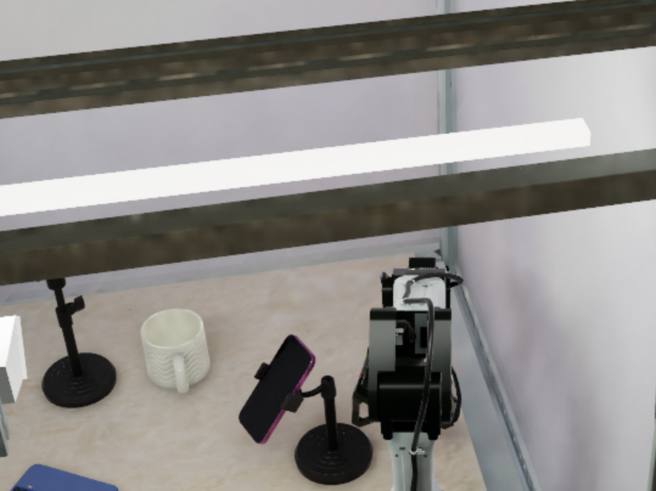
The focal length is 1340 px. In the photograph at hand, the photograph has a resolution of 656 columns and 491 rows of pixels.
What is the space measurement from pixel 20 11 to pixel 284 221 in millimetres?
1150

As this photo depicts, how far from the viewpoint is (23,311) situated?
228.0cm

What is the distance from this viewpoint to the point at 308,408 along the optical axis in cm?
204.2

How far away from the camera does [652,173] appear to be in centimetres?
103.8

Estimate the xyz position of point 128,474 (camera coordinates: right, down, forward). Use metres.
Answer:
(-0.287, 0.331, 1.958)

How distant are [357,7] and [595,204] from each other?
1120 mm

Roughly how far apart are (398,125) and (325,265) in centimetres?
27.9

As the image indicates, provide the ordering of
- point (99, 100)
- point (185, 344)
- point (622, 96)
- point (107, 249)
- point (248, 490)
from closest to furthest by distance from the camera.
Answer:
point (99, 100) → point (107, 249) → point (622, 96) → point (248, 490) → point (185, 344)

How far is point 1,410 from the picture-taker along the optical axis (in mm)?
1116

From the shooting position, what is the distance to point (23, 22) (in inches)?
80.49

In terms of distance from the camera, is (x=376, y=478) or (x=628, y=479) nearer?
(x=628, y=479)

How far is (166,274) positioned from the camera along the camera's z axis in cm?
234.9

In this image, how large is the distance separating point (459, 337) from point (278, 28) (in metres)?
0.582

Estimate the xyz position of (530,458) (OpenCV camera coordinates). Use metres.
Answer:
(0.303, 0.320, 2.000)

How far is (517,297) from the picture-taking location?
6.341 ft

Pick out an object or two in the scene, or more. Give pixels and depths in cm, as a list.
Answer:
- mug (166, 338): 215.2 cm
- blue phone (57, 489): 193.3 cm
- tall black phone stand (63, 388): 209.0 cm
- purple phone (297, 362): 182.3 cm

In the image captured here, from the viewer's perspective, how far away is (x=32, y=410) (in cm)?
208.3

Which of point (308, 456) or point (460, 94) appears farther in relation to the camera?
point (460, 94)
